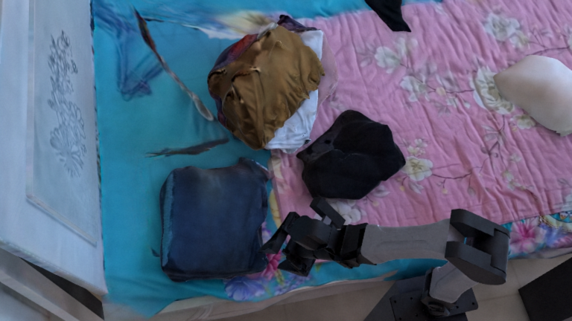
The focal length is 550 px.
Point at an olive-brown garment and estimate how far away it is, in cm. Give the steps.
Pixel: (264, 97)
Edges: (225, 122), (303, 44)
Apparent span = √((303 − 225)² + (122 − 44)²) = 110 px
Actual span ≈ 27.4 cm
Depth = focal length × actual span / apparent span = 550 × 27.4 / 110 = 137.0 cm
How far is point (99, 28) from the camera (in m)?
1.626
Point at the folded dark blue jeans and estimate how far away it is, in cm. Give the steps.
Pixel: (216, 228)
Edges: (214, 168), (216, 278)
Apparent span = √((216 − 214)² + (278 − 168)²) = 110 px
Actual span ≈ 28.4 cm
Depth = focal length × actual span / apparent span = 550 × 28.4 / 110 = 142.0 cm
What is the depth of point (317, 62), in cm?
137.9
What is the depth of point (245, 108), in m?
1.302
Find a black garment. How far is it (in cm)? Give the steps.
Pixel: (364, 158)
Edges: (307, 188), (389, 128)
Apparent span = √((389 − 307)² + (188 − 128)²) = 102 px
Actual span ≈ 27.3 cm
Depth = focal length × actual span / apparent span = 550 × 27.3 / 102 = 147.2 cm
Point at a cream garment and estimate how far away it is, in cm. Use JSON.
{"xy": [526, 86], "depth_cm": 155.2}
